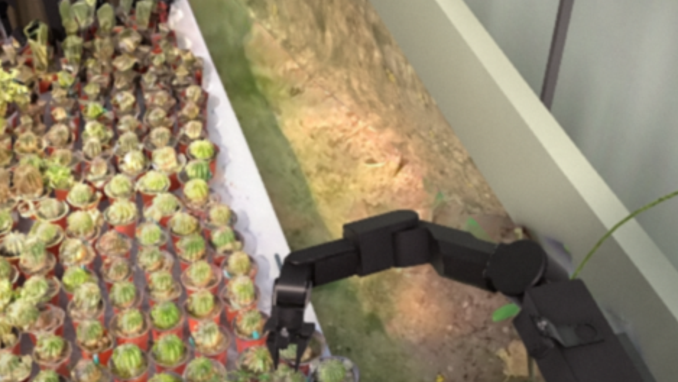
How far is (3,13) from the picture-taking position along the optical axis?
3.348 meters

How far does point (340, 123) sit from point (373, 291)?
0.873m

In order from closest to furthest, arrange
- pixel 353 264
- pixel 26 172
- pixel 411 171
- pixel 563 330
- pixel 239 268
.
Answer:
1. pixel 563 330
2. pixel 353 264
3. pixel 239 268
4. pixel 26 172
5. pixel 411 171

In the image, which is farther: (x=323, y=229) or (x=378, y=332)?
(x=323, y=229)

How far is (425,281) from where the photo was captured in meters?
3.360

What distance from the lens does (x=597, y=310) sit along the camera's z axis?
1.900 meters

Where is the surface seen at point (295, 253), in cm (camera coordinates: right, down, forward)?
(-9.1, 13.2, 219.5)

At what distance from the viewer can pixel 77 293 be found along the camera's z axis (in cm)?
246.4

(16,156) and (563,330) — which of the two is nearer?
(563,330)

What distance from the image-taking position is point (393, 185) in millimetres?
3692

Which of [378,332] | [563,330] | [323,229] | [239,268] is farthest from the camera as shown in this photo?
[323,229]

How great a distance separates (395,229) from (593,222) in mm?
1024

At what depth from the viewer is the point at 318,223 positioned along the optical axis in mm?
3523

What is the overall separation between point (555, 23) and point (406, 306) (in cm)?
103.0

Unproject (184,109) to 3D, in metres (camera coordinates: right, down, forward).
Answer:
(-0.455, -0.240, 3.083)

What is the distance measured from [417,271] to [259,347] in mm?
1118

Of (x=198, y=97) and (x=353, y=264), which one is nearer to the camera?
(x=353, y=264)

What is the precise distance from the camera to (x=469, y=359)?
312.5 centimetres

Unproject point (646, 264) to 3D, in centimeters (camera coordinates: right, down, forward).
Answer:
(85.4, 20.2, 288.0)

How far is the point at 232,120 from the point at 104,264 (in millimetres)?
800

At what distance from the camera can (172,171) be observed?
289.9cm

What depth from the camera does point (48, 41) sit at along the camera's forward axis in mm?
3410

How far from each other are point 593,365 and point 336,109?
2366 millimetres
